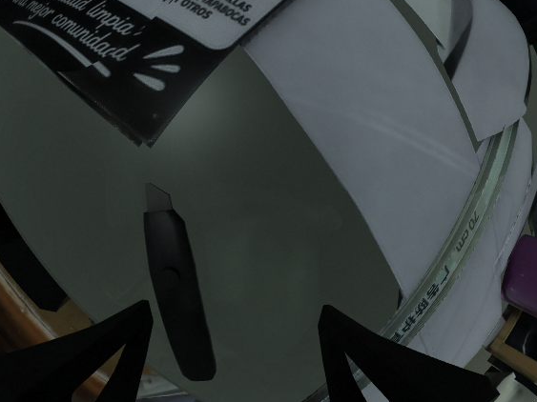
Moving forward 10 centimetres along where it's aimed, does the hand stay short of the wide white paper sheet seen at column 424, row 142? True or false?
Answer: false
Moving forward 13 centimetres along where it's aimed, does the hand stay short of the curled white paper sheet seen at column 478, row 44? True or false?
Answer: false
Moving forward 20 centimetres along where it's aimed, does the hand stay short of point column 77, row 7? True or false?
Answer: false
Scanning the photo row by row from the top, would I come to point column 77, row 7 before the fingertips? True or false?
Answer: true
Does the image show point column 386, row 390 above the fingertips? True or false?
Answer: false
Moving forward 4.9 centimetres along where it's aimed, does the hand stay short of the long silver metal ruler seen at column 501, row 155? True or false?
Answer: true
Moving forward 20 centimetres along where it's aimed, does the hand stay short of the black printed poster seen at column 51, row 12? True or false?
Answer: false
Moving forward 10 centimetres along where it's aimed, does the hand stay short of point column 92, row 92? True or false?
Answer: false
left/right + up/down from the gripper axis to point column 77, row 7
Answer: 11.6 centimetres to the left / 17.4 centimetres up
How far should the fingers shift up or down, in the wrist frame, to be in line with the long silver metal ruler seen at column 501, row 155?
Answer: 7.1 centimetres up
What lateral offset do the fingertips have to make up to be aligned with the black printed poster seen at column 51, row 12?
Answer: 14.1 centimetres to the left
